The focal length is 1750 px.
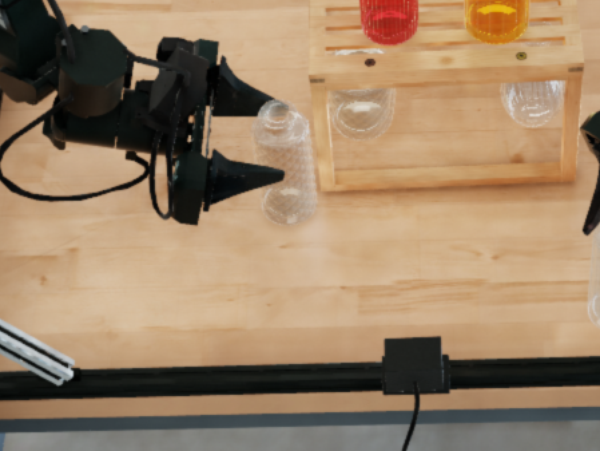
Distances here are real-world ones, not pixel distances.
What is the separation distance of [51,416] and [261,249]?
0.831ft

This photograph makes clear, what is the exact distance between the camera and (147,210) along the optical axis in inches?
67.86

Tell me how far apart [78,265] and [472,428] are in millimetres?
892

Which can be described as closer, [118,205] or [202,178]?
[202,178]

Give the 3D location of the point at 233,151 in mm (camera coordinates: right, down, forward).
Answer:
(-67, -74, 1765)

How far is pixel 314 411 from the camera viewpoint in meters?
1.59

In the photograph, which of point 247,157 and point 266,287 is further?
point 247,157

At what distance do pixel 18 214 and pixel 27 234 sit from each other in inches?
1.13

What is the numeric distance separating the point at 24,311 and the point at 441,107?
46.7 cm

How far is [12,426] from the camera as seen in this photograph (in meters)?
1.67

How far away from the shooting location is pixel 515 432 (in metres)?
2.41

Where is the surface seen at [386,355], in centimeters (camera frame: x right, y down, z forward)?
(7.6, 11.3, 152.0)

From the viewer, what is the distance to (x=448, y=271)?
1648mm

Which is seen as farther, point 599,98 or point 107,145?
point 599,98

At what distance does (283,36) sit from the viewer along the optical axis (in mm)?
1864

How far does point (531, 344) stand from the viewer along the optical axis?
158.7 centimetres

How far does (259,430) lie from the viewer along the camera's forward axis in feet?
8.01
